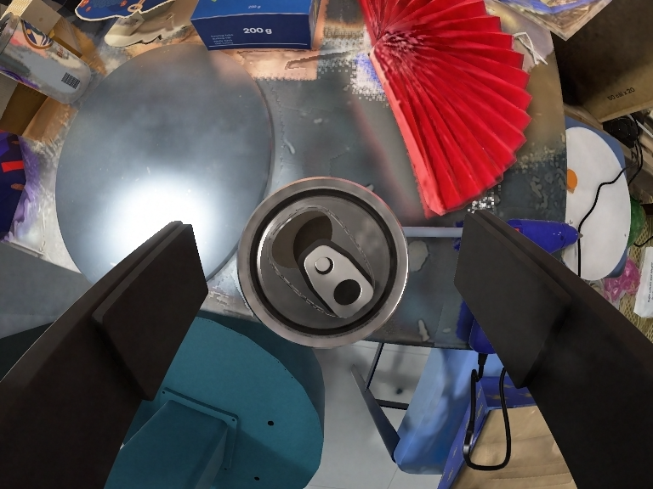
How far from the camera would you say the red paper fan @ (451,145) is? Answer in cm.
20.2 cm.

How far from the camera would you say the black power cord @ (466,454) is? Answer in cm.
15.9 cm.

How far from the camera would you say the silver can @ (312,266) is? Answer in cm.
8.6 cm.

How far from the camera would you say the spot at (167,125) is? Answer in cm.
21.2 cm.

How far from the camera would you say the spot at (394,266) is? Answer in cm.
8.9 cm.

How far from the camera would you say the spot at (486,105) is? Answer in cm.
19.7 cm.

